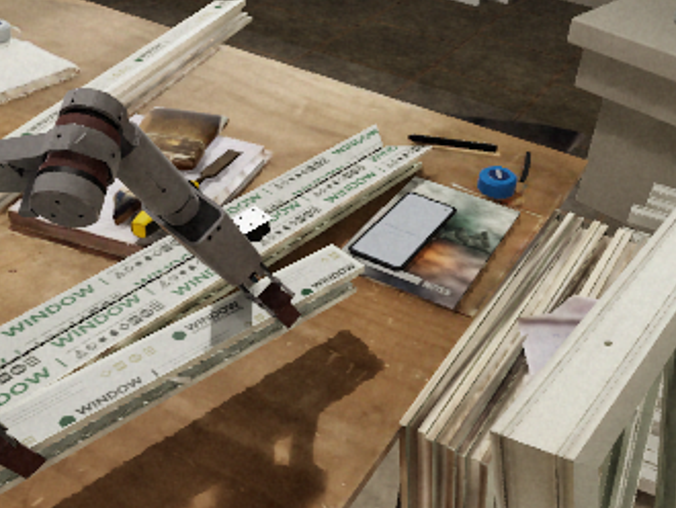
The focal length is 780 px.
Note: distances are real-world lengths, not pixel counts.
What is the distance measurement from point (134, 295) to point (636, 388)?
56.4 centimetres

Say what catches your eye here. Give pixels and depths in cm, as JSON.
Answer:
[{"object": "white window profile", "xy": [46, 410], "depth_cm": 69.9}]

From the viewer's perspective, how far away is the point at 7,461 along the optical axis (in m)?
0.647

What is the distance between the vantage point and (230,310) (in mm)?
815

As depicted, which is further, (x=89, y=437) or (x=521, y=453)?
(x=89, y=437)

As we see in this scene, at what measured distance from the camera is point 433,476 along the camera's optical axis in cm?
82.8

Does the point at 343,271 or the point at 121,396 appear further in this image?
the point at 343,271

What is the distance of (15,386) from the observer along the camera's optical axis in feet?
2.585

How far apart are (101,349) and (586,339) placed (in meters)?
0.498

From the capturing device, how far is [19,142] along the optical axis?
1.877ft

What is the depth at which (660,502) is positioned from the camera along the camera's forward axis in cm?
111.1

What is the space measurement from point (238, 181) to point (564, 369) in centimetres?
69.5

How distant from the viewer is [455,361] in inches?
35.74

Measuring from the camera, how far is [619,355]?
58.5cm

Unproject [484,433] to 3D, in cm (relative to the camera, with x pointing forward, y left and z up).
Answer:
(82.8, -15.9, -19.4)

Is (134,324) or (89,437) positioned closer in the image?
(89,437)

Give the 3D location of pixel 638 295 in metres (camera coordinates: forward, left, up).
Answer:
(0.652, -0.260, -0.036)

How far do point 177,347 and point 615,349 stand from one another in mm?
412
